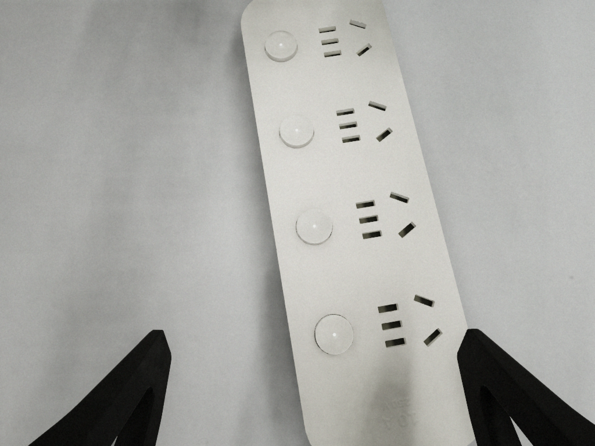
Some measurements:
- Taking the spot at pixel <318, 309> as the closer one, how much farther is the spot at pixel <75, 129>? In inches, please.
- About 2.0 inches.
- distance from the spot at pixel <352, 362> to the spot at pixel <318, 309>? In inches, please.
- My estimate is 0.9 inches.
- Find the depth of the spot at pixel <70, 90>. In inches, please.
- It's about 7.9 inches away.
- camera to the spot at pixel <528, 15> longer than camera to the spot at pixel <352, 362>? Return a boolean.
- true
- At what distance from the camera does the spot at pixel <157, 61> appear? In inches, please.
- Somewhere near 8.0 inches.
- I'm wondering how far the spot at pixel <528, 15> is from the spot at pixel <70, 90>. In inches, please.
- My estimate is 10.0 inches.
- depth of the spot at pixel <222, 188>
In inches, please.
- Around 7.4 inches.
